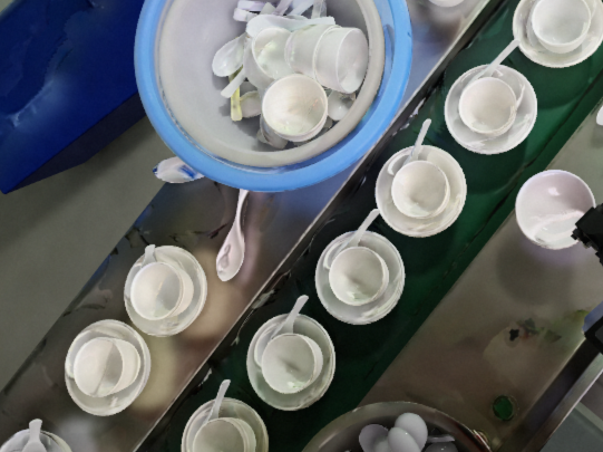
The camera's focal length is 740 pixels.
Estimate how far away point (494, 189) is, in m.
0.940
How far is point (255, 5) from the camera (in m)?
0.971
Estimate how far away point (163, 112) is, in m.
0.892
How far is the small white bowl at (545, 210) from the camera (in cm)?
82.4
